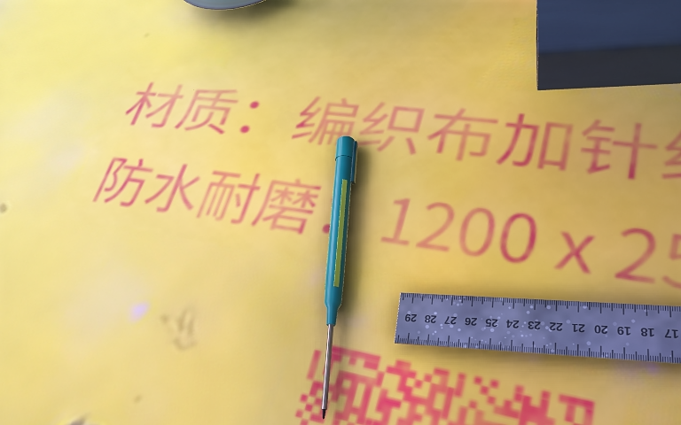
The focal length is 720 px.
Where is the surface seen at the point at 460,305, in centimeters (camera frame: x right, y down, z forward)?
(6.0, 4.6, 35.8)

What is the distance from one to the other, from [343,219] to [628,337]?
159mm

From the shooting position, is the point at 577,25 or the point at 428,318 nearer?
the point at 577,25

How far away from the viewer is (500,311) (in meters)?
0.35

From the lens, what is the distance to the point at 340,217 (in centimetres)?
40.3

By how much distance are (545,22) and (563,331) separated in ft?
0.47

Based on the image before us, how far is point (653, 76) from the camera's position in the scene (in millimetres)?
303

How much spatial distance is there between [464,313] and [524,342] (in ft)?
0.10

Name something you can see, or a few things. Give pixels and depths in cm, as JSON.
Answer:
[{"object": "grey steel square ruler", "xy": [602, 324], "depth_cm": 33.5}]

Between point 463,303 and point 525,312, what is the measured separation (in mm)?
30

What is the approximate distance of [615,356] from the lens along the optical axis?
32.7cm

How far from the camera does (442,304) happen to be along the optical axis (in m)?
0.36

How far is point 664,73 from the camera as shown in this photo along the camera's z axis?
30.0cm

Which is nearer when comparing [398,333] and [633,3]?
[633,3]

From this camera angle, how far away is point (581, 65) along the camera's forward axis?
302 millimetres

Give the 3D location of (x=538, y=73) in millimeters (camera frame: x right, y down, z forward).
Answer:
(85, -60, 309)

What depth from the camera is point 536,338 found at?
0.34 m

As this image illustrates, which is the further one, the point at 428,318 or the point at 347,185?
the point at 347,185
